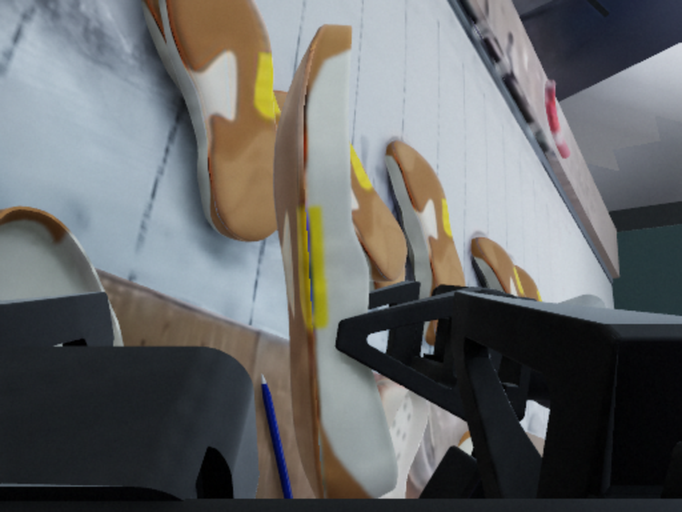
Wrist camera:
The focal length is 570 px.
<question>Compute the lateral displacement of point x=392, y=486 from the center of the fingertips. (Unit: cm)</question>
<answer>4.2 centimeters to the right</answer>
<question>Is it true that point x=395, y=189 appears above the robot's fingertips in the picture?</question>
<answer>yes</answer>
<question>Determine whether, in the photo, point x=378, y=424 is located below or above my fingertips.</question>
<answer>below</answer>
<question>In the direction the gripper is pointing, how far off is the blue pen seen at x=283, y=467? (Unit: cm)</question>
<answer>~26.7 centimeters</answer>
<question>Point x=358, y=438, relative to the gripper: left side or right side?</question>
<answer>right</answer>
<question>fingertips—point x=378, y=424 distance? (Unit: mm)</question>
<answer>~166 millimeters</answer>
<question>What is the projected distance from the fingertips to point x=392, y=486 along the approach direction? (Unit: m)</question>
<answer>~0.111 meters</answer>
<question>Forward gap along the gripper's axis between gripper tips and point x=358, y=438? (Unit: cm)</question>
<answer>~10.5 centimeters</answer>
